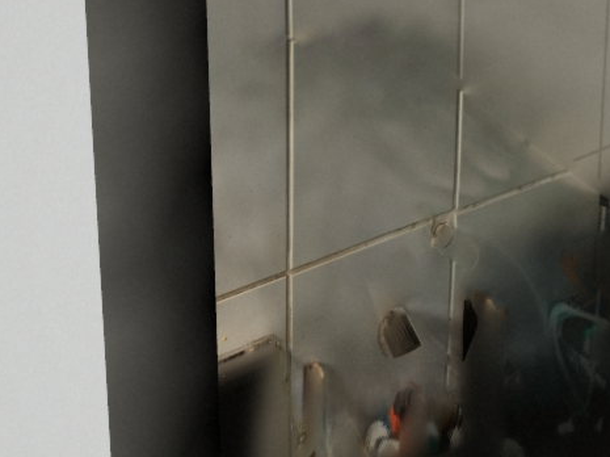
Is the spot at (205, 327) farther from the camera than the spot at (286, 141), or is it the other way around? The spot at (286, 141) is further away.
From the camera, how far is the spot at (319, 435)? Roughly 11.5 ft from the viewpoint.
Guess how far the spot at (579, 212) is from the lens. It's 12.2 ft away.
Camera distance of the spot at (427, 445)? Roughly 12.1 ft.
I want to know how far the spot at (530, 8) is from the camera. It's about 11.4 ft away.
